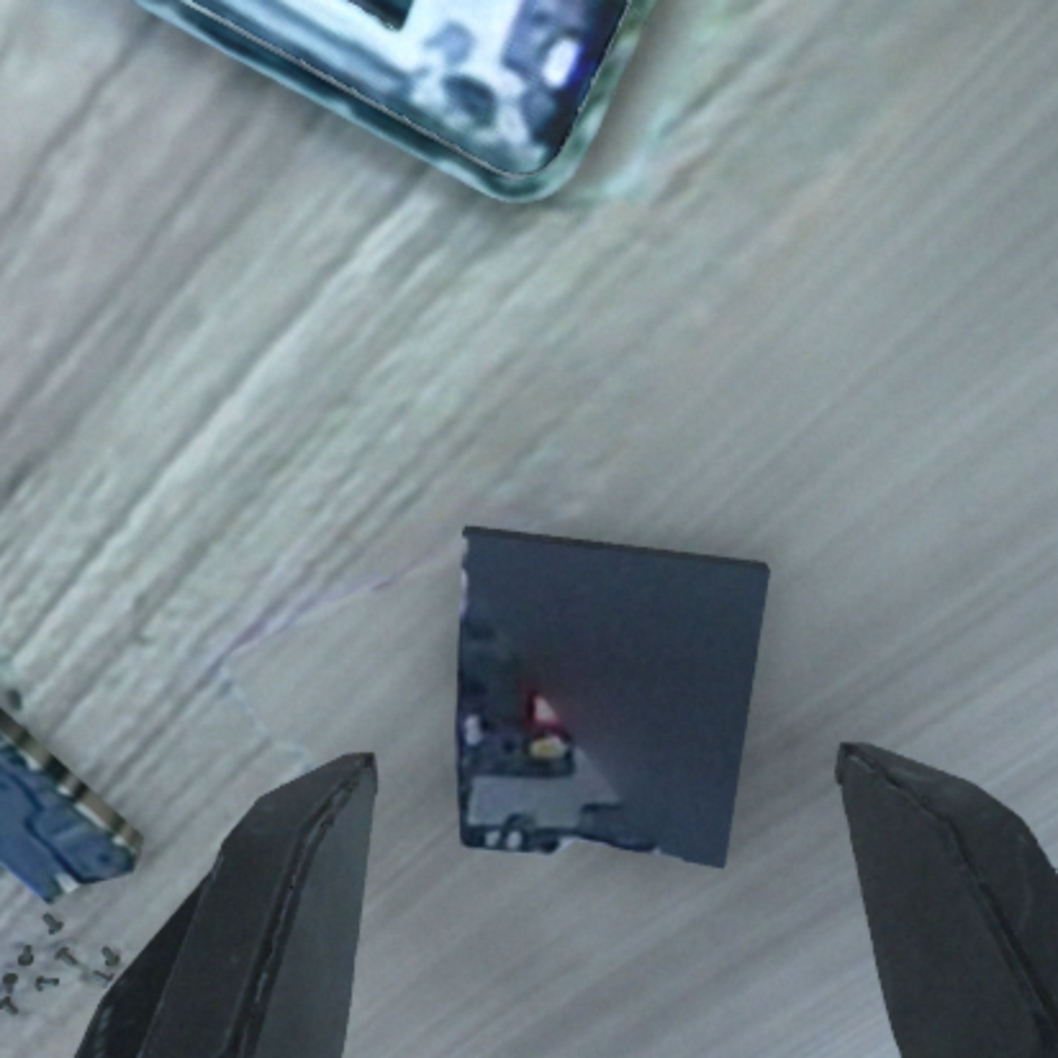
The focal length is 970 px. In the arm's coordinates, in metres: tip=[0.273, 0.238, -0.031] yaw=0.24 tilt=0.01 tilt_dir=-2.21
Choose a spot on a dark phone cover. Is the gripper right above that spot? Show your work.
Dark phone cover: pixel (648, 725)
Going straight down, the gripper lands at: (600, 662)
Offset right in the image: about 0.008 m
Offset up in the image: about -0.011 m
Image right, in the arm's axes = (cos(yaw), sin(yaw)) = (cos(0.24), sin(0.24)) = (0.971, 0.238)
Image up, in the arm's axes = (-sin(yaw), cos(yaw)) = (-0.238, 0.971)
Move = offset right * image right + offset up * image up = 0.008 * (0.971, 0.238) + (-0.011) * (-0.238, 0.971) = (0.010, -0.009) m
New position = tip + move = (0.273, 0.238) + (0.010, -0.009) = (0.283, 0.229) m
Distance to move = sqrt(0.010^2 + (-0.009)^2) = 0.013 m
Lined up (within 0.02 m)? 0.013 < 0.02, so yes
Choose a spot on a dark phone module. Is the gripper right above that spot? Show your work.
Dark phone module: pixel (57, 843)
Going straight down, the gripper lands at: (600, 662)
Offset right in the image: about -0.086 m
Offset up in the image: about -0.033 m
Image right, in the arm's axes = (cos(yaw), sin(yaw)) = (cos(0.24), sin(0.24)) = (0.971, 0.238)
Image up, in the arm's axes = (-sin(yaw), cos(yaw)) = (-0.238, 0.971)
Move = offset right * image right + offset up * image up = -0.086 * (0.971, 0.238) + (-0.033) * (-0.238, 0.971) = (-0.076, -0.053) m
New position = tip + move = (0.273, 0.238) + (-0.076, -0.053) = (0.197, 0.185) m
Distance to move = sqrt((-0.076)^2 + (-0.053)^2) = 0.093 m
Lined up (within 0.02 m)? 0.093 >= 0.02, so no
